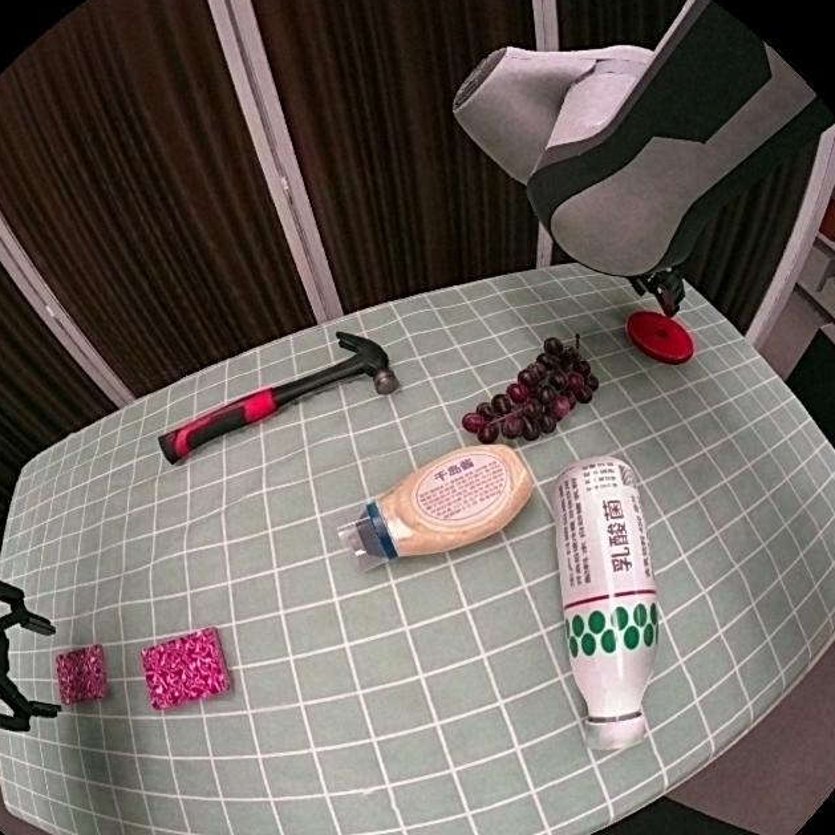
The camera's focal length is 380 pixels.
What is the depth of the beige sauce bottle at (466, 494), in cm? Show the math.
True size ≈ 12.1 cm
Opposite edges: (377, 533), (526, 469)
Size in the image = √((526 − 377)² + (533 − 469)²) = 162 px
Depth = focal length × true size / size in the image = 380 × 12.1 / 162 = 28.4 cm
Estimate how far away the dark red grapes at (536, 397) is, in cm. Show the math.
True size ≈ 5.8 cm
Opposite edges: (517, 377), (559, 422)
Size in the image = √((559 − 517)² + (422 − 377)²) = 62 px
Depth = focal length × true size / size in the image = 380 × 5.8 / 62 = 35.5 cm
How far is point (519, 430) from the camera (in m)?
0.322
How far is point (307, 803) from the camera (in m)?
0.191
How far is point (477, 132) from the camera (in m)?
0.203
